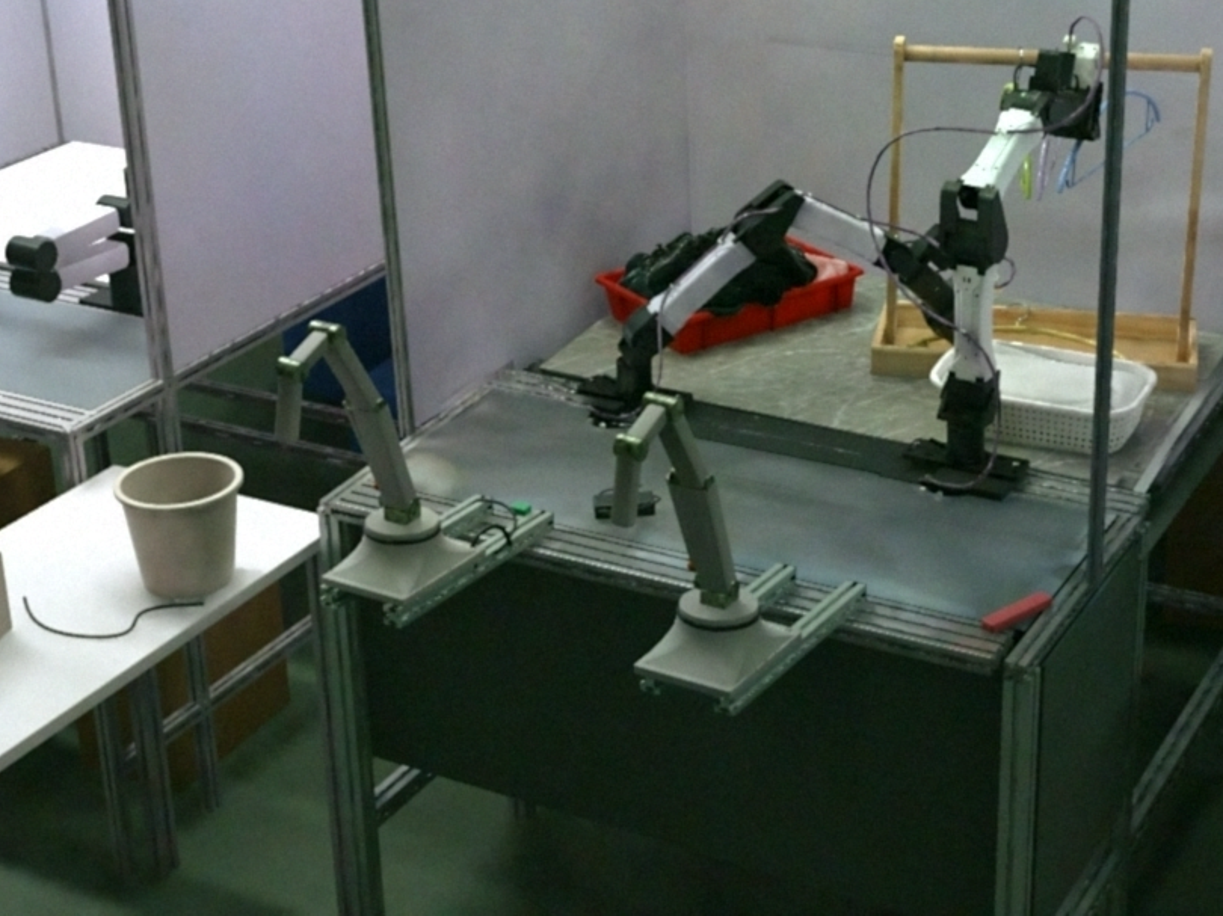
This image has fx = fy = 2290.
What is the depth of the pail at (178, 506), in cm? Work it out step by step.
Actual span: about 24.1 cm
Edges: (178, 454), (178, 600)
Apparent span = 600 - 454 = 146 px
Distance = focal length * actual span / apparent span = 2290 * 24.1 / 146 = 378.0 cm
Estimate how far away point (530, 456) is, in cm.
381.0
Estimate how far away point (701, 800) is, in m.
3.60
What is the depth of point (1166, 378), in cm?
398.9
